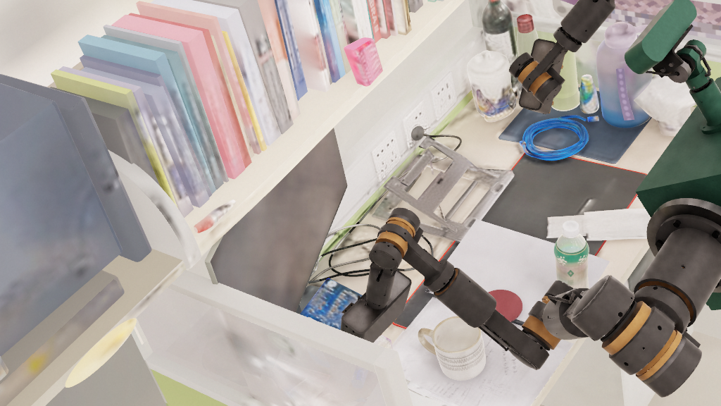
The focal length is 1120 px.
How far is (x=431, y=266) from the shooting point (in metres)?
1.80

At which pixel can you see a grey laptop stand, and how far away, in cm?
(496, 176), 245.0 cm

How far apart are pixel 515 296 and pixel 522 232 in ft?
0.65

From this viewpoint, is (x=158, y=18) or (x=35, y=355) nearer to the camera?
(x=35, y=355)

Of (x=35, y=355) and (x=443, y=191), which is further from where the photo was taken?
(x=443, y=191)

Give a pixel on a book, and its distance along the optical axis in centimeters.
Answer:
(182, 196), 174.4 centimeters

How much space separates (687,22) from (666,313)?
462mm

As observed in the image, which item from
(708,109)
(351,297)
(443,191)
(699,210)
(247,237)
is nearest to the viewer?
(699,210)

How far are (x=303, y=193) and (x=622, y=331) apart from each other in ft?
2.48

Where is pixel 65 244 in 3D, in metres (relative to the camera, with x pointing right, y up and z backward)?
(-0.419, -0.059, -1.588)

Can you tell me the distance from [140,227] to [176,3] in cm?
37.1

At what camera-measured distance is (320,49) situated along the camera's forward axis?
75.25 inches

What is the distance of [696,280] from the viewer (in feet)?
5.10

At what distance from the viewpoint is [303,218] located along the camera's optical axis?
2074mm

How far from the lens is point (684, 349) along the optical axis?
58.95 inches

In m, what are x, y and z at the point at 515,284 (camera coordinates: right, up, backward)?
(0.303, -0.159, -2.190)

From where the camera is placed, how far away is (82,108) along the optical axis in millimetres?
1543

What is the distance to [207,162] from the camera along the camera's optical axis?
5.797ft

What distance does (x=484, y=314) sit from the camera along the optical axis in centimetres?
182.0
